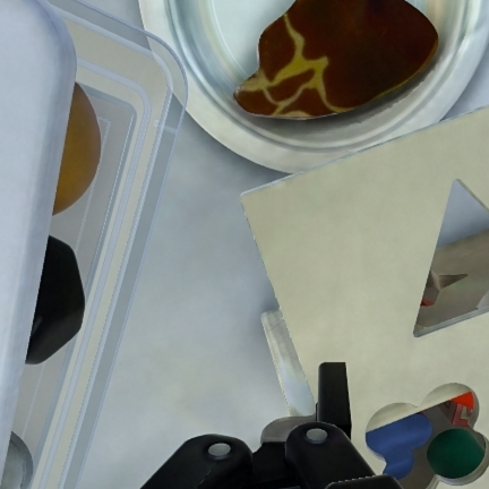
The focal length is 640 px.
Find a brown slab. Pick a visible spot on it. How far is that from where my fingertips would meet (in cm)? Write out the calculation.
Where the fingertips would meet: pixel (436, 394), depth ≈ 17.1 cm
Brown slab: pixel (335, 63), depth ≈ 27.7 cm
Forward = object depth - fingertip depth = 27.7 - 17.1 = 10.6 cm
Right of the fingertips ≈ -2.3 cm
Down from the fingertips ≈ -12.9 cm
Straight-line distance = √(forward² + right² + down²) = √(10.6² + (-2.3)² + (-12.9)²) = 16.9 cm
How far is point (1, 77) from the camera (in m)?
0.153
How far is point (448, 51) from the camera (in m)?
0.288
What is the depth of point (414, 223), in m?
0.186
